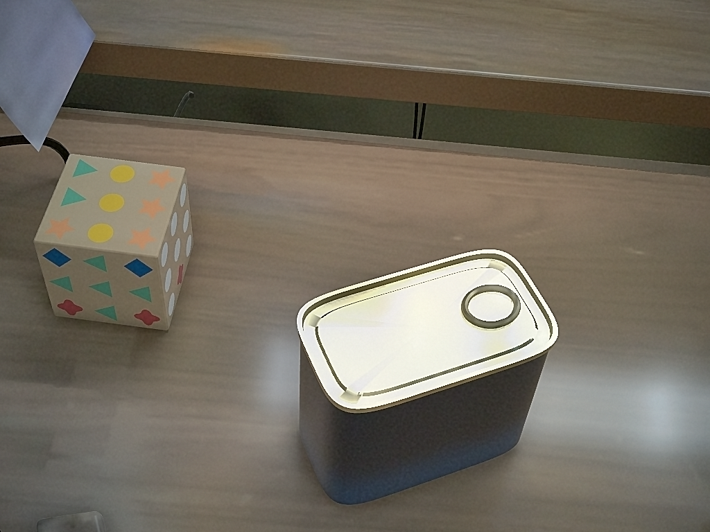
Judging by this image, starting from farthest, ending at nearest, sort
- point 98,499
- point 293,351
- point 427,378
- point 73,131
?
1. point 73,131
2. point 293,351
3. point 98,499
4. point 427,378

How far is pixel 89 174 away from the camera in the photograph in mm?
501

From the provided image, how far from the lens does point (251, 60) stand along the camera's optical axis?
588 millimetres

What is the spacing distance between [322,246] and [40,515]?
193 millimetres

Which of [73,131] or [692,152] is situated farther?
[692,152]

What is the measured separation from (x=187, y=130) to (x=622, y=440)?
0.29 metres

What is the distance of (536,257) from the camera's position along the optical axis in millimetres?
556

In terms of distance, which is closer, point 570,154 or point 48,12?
point 48,12

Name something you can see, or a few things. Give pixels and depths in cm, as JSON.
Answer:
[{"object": "beige patterned cube", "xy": [126, 227], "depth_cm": 48.2}]

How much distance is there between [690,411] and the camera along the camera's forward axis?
50.1 cm

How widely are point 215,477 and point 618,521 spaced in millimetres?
176

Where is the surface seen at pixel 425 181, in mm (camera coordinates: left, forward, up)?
(-39, 587, 46)

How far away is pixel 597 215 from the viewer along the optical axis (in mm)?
577

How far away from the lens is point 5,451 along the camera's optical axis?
471mm

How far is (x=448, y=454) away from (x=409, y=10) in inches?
10.95

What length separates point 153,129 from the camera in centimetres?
60.2

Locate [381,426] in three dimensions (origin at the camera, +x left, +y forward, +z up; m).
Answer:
(-0.010, 0.413, -0.062)

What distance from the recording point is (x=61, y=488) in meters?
0.46
